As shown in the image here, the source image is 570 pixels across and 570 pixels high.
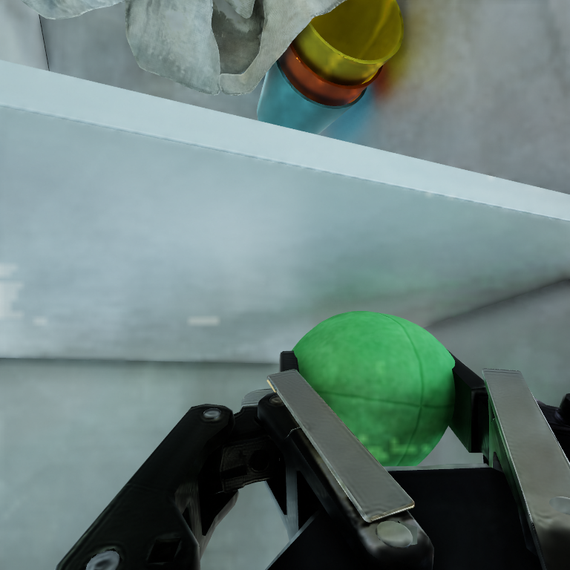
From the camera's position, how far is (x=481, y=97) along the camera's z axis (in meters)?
0.21

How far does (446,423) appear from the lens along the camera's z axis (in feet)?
0.46

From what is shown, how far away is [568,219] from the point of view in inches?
4.42

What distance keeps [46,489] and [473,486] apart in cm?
28.5

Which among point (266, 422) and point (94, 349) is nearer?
point (266, 422)

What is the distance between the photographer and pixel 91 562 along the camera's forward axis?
6.8 centimetres

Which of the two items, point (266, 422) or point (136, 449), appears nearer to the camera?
point (266, 422)

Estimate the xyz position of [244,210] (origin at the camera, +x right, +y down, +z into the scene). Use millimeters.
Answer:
(-10, -18, 101)

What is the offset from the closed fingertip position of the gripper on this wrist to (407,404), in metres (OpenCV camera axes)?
(0.008, 0.004, -0.036)

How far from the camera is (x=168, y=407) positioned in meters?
0.31

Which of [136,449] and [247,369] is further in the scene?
[247,369]

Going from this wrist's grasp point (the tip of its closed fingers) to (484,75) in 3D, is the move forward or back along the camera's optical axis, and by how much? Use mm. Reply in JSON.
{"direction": "forward", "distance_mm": 41}

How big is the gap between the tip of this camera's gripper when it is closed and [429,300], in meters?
0.04

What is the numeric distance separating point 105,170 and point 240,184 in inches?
1.08

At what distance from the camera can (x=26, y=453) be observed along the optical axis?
0.898 ft

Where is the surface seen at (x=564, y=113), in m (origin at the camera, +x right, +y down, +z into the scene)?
(0.114, -0.070, 0.168)

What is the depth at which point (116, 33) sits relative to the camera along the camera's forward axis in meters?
0.32

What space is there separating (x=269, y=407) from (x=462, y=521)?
0.176 feet

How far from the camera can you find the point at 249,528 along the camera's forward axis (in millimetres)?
308

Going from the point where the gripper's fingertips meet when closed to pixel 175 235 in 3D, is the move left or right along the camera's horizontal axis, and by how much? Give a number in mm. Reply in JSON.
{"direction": "left", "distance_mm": 61}

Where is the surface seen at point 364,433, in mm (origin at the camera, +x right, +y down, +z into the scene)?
(25, 48, 133)

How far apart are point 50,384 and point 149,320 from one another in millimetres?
143

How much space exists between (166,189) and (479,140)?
0.18 meters

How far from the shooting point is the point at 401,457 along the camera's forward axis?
136 mm

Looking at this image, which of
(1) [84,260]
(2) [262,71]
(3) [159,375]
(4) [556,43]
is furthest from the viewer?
(3) [159,375]

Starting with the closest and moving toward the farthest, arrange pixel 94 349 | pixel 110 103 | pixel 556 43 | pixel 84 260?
1. pixel 110 103
2. pixel 84 260
3. pixel 556 43
4. pixel 94 349
